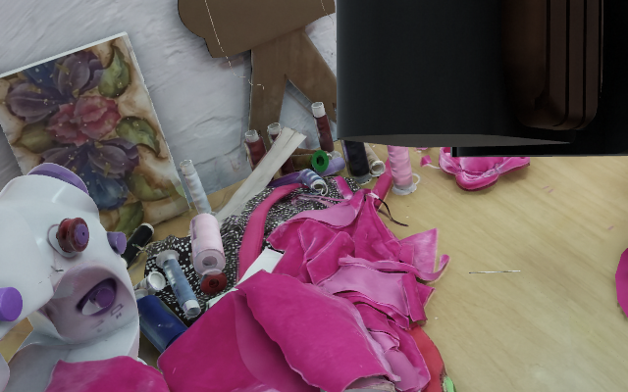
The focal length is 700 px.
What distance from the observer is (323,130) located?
700 millimetres

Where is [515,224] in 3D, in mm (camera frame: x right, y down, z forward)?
(163, 23, 566)

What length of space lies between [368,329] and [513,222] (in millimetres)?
173

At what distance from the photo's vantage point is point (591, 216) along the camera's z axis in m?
0.555

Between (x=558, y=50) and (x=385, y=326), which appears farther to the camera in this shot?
(x=385, y=326)

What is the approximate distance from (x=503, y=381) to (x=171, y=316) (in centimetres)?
24.1

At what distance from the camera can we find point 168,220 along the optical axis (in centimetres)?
69.1

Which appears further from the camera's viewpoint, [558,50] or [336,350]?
[336,350]

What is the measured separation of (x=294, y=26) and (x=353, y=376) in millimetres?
399

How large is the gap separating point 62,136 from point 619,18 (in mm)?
633

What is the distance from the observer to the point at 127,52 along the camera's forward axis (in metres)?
0.644

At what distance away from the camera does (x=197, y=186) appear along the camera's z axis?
653mm

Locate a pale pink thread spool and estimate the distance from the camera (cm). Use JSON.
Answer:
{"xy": [205, 259], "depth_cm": 53.2}

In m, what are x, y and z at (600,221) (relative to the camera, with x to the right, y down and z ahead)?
(0.224, 0.020, 0.547)

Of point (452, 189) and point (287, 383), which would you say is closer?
point (287, 383)

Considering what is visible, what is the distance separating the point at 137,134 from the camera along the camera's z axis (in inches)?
26.08

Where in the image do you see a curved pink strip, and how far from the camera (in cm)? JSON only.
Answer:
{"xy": [248, 240], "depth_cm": 56.5}

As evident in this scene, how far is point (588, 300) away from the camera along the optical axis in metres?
0.480

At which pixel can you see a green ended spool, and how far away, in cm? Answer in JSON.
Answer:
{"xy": [314, 162], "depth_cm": 67.4}

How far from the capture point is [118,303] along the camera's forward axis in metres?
0.476
